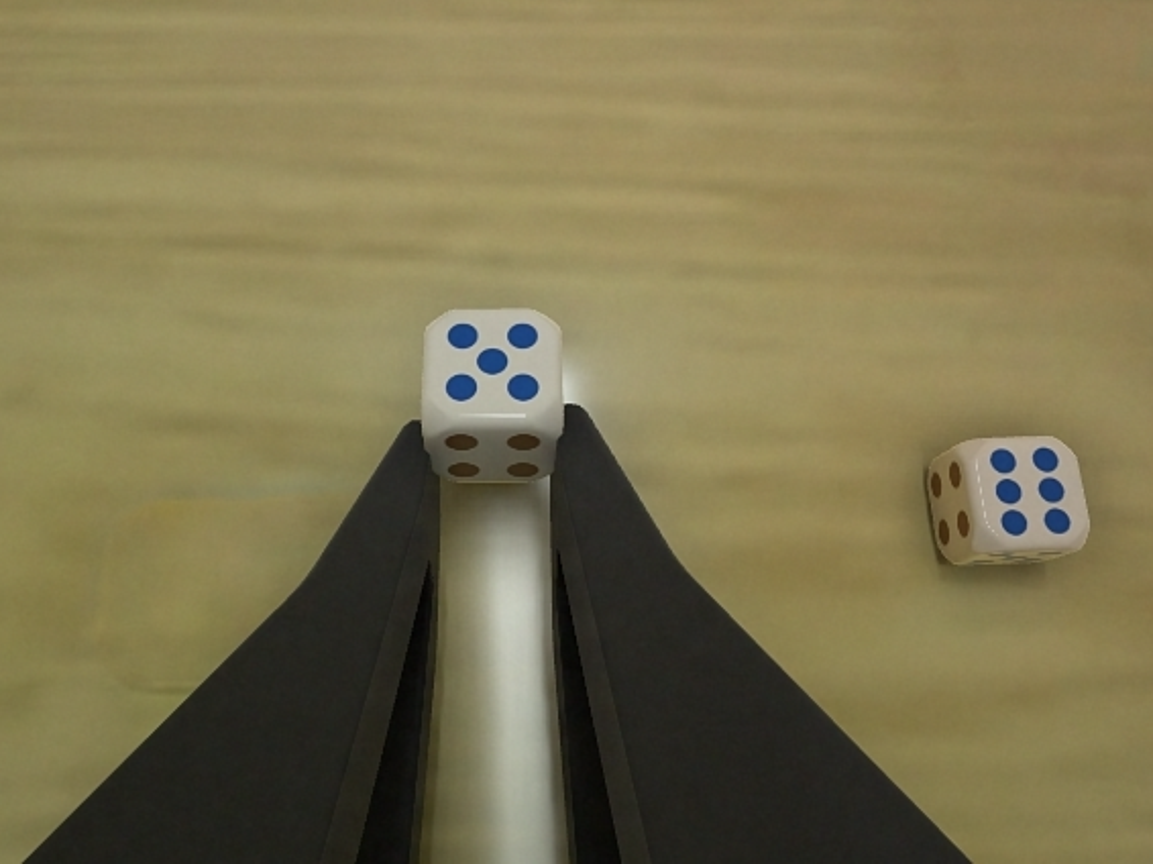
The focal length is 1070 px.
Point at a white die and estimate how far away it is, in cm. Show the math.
Position in the image: (498, 414)
Endpoints: (492, 309), (492, 482)
Apparent span = 482 − 309 = 173 px
Real span ≈ 1.8 cm
Depth = focal length × real span / apparent span = 1070 × 1.8 / 173 = 11.1 cm
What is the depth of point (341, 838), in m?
0.064
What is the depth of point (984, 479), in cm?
12.8
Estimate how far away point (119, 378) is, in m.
0.147
